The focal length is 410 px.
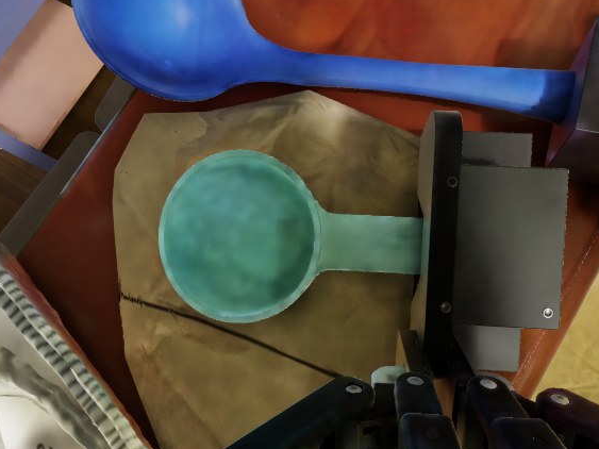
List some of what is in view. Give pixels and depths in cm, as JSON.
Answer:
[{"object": "blue ladle", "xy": [184, 21], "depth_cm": 24.7}]

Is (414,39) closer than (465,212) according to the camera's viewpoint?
No

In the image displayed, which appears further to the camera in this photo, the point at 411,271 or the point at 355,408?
the point at 411,271

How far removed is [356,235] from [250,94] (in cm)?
12.1

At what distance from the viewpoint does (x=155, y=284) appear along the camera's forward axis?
0.220 meters

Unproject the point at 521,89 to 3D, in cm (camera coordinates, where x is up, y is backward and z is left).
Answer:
(5.8, -17.6, -9.8)

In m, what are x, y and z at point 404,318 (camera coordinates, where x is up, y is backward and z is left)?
(-0.044, -0.182, -0.049)

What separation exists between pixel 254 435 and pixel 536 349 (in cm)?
14.0

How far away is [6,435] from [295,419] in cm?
18.5

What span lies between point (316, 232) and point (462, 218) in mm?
56

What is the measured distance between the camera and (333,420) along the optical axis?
3.83 inches

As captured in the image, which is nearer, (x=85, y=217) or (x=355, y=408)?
(x=355, y=408)

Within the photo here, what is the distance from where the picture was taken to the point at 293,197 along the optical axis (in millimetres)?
194

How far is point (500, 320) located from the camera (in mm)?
129

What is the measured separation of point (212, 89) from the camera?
225 mm

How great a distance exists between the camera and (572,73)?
172 mm

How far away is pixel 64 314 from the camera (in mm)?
231

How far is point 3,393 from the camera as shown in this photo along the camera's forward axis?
8.59 inches
